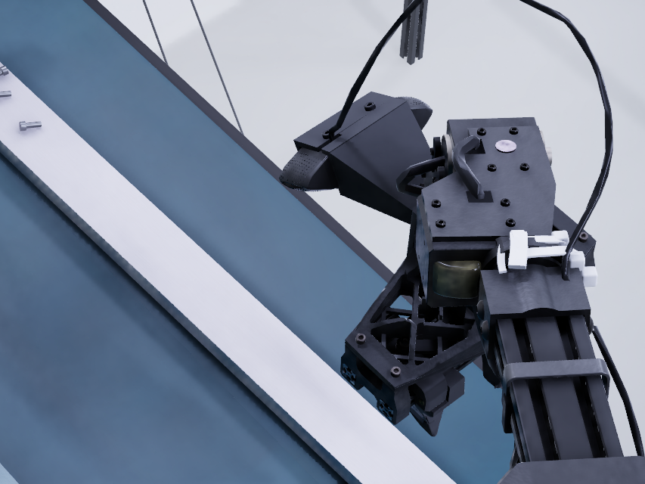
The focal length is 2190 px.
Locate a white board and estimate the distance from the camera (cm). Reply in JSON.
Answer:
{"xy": [61, 154], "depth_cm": 152.2}

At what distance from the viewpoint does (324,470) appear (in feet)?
4.567

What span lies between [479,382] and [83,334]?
0.864ft

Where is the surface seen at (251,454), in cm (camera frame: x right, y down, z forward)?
(-4.5, 13.6, 139.7)

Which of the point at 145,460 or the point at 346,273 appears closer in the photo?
the point at 145,460

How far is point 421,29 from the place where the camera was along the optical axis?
2553 mm

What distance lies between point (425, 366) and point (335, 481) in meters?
0.260

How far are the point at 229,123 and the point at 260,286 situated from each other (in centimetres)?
14.6

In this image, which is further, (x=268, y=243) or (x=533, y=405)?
(x=268, y=243)

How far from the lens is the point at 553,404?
0.928 m

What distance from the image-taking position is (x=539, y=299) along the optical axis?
0.977 meters

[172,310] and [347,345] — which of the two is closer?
[347,345]

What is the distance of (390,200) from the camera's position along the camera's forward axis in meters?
1.169

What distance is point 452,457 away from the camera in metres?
1.401

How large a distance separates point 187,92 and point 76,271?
17.7cm

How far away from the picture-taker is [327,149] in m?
1.172

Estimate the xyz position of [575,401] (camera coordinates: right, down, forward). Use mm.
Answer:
(107, 68, 930)

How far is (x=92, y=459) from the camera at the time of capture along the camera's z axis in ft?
4.565
